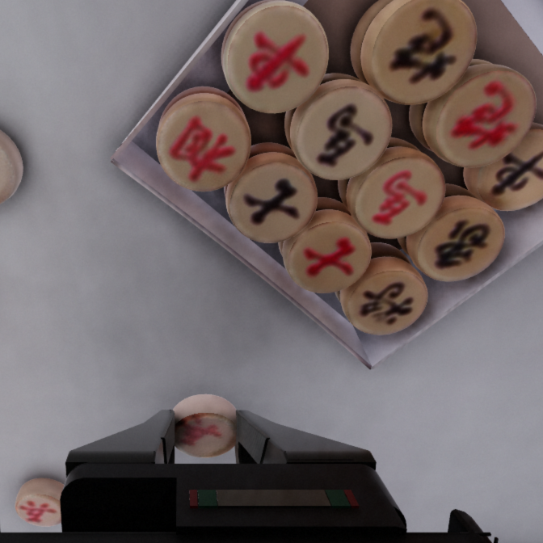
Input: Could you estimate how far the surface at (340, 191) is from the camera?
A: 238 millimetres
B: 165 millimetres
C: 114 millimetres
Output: B
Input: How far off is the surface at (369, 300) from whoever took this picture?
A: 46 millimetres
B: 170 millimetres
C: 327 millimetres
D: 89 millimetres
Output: B
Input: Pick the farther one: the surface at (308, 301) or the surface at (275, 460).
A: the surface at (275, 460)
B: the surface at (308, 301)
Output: B
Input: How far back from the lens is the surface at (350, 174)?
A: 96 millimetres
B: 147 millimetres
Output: B
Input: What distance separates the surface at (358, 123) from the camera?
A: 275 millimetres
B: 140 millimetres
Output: B
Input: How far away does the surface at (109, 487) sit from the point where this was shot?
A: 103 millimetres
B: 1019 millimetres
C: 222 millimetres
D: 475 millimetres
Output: A
